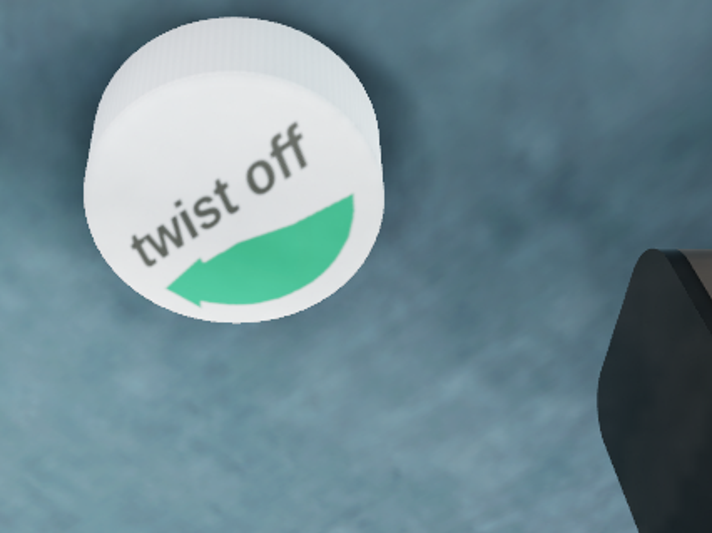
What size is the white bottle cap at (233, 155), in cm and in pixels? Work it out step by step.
True size ≈ 3.4 cm
Edges: (233, 16), (233, 322)
Apparent size = 322 - 16 = 306 px
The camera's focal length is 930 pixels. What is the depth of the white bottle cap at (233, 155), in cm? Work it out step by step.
Depth = focal length · true size / apparent size = 930 · 3.4 / 306 = 10.3 cm
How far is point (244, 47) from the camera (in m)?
0.092
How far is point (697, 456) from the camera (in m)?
0.069
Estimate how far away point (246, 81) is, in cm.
8.9
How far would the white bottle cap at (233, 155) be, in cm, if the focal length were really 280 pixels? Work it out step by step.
Depth = focal length · true size / apparent size = 280 · 3.4 / 306 = 3.1 cm
